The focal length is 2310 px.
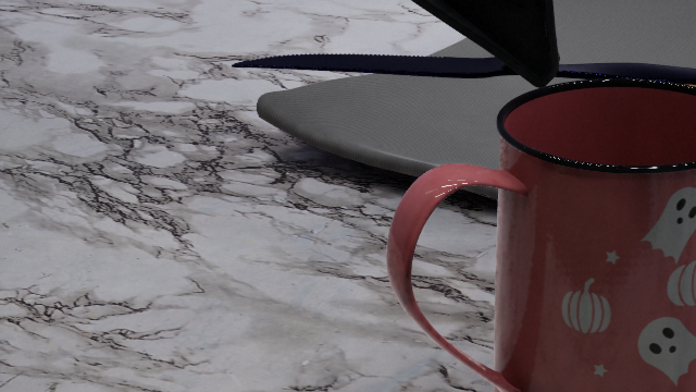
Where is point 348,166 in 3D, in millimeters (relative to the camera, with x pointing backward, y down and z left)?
(-1073, -14, 0)

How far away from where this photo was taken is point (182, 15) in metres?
1.291

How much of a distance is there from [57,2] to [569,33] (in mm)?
296

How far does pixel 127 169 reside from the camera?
1072 millimetres

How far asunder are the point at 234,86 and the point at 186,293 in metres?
0.256

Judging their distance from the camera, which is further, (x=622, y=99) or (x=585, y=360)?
(x=622, y=99)

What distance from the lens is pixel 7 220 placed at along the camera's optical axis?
101.6cm

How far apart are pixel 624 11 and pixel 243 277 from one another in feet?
1.284

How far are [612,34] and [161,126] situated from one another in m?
0.264

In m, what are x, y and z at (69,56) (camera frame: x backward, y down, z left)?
(-1.227, -0.074, 0.148)

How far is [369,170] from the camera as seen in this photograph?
1.067m

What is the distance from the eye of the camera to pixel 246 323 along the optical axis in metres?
0.914

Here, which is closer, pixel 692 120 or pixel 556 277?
pixel 556 277

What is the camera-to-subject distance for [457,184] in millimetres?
746

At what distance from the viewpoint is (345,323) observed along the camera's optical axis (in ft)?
2.994

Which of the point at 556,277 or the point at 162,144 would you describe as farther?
the point at 162,144

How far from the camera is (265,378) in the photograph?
2.850 feet
